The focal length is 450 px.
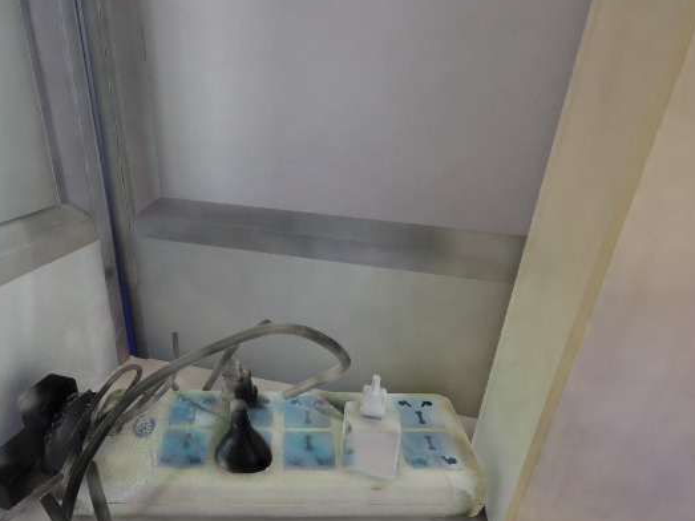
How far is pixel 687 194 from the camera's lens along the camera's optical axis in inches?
7.16

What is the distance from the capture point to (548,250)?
26.0cm

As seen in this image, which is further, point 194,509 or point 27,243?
point 27,243

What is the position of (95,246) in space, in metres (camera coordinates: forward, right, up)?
(0.358, -0.210, 0.011)

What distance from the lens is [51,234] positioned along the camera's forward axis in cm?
30.9

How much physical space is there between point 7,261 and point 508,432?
1.101ft

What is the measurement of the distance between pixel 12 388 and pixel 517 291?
34.7 cm

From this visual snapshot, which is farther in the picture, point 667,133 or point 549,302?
point 549,302

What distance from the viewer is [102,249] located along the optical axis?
0.37 m

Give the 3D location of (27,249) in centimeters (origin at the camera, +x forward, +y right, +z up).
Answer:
(28.9, -21.8, 0.7)

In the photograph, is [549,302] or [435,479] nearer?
[549,302]

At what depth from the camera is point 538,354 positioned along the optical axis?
249mm

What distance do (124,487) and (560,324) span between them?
261mm

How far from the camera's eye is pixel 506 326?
31.1 centimetres

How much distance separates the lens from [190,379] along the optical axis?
0.40 meters

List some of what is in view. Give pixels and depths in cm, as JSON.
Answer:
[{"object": "black plug", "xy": [230, 455], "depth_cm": 25.9}, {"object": "black adapter", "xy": [9, 477], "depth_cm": 24.2}, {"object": "white charger", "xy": [359, 448], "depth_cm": 26.5}]

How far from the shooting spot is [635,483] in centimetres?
22.9

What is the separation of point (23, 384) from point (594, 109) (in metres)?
0.39
